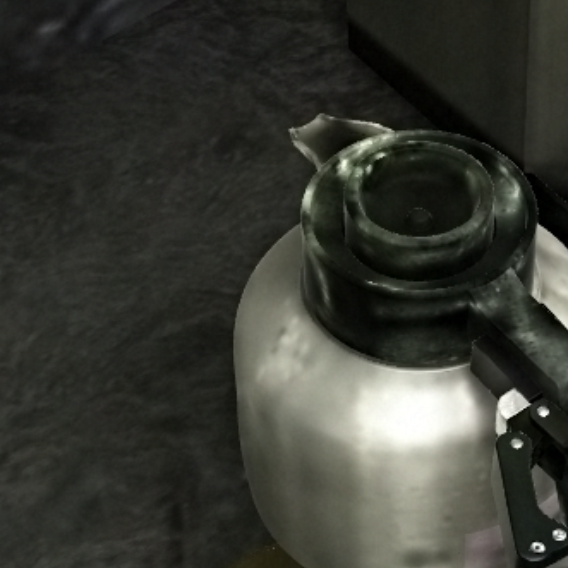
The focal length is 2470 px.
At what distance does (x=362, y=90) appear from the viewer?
1.607 meters

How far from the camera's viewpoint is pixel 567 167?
1.497m

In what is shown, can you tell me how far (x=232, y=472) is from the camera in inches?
55.50

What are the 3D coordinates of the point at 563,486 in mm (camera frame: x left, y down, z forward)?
(-111, 81, 982)

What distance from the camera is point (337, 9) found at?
1.659m

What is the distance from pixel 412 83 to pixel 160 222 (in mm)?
183

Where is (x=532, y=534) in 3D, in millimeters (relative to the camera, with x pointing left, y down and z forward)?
(-95, 96, 940)

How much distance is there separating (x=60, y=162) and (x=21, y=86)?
0.249 ft

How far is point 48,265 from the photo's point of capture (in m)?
1.522

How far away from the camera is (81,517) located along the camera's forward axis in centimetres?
139.5

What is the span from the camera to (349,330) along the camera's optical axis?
40.43 inches

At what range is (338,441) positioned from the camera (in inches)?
40.62

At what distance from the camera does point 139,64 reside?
1.635m

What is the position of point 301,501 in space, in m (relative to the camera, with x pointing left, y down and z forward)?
(-0.007, 0.095, 1.073)

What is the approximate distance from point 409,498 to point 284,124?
0.586m
